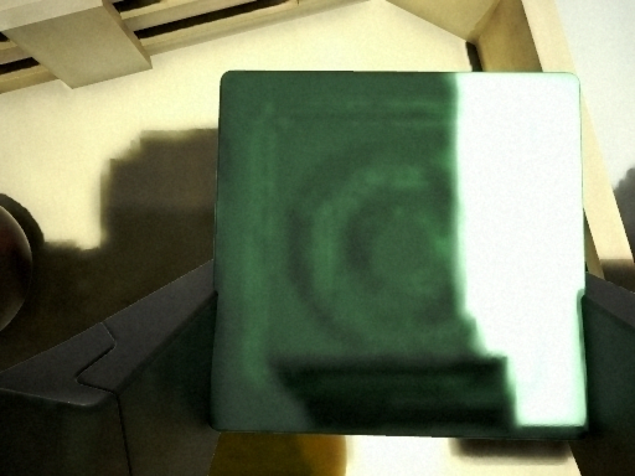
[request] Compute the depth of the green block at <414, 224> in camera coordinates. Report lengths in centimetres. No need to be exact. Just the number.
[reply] 9
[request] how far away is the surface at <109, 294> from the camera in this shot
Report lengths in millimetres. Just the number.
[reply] 218
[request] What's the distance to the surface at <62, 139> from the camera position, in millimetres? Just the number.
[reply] 224
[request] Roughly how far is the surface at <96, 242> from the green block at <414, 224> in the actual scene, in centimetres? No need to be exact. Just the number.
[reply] 16
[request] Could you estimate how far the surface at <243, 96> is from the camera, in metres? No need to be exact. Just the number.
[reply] 0.09
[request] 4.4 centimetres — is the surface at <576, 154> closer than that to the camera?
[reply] no
